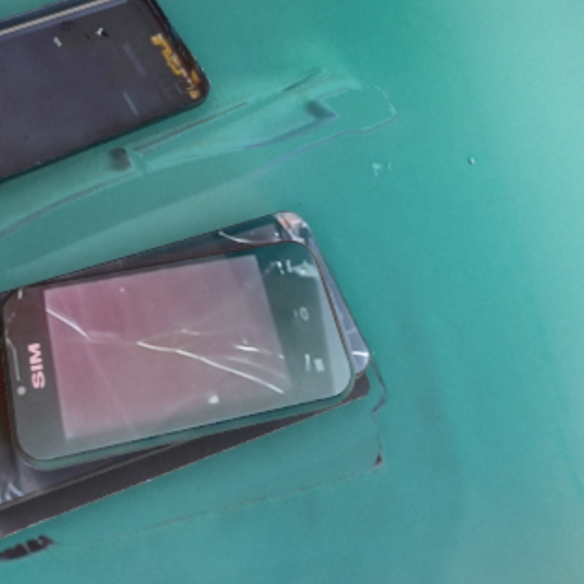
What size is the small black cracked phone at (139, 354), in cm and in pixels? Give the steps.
True size ≈ 11.6 cm
Edges: (5, 385), (335, 311)
Size in pixels = √((335 − 5)² + (385 − 311)²) = 338 px
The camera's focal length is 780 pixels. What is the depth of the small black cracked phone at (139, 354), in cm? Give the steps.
Distance = focal length × true size / size in pixels = 780 × 11.6 / 338 = 26.8 cm
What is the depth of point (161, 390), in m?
0.259
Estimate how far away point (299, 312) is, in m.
0.278
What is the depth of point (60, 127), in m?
0.333
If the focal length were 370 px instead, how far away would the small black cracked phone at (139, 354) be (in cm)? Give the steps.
Distance = focal length × true size / size in pixels = 370 × 11.6 / 338 = 12.7 cm
